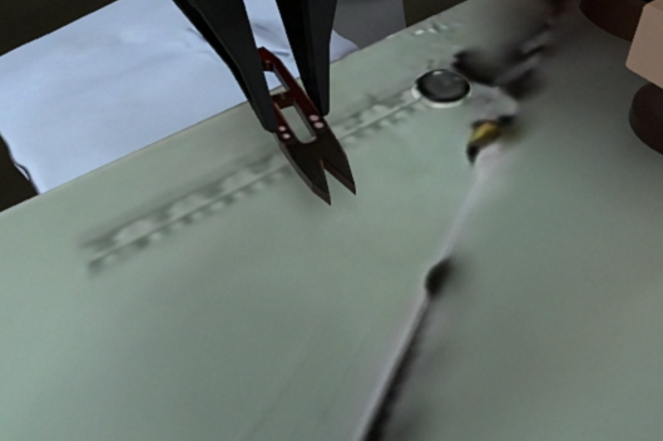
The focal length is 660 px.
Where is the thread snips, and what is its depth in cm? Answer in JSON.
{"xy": [313, 149], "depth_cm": 27.6}
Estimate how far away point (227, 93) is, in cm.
55.7
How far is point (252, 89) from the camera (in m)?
0.269
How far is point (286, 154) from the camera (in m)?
0.280
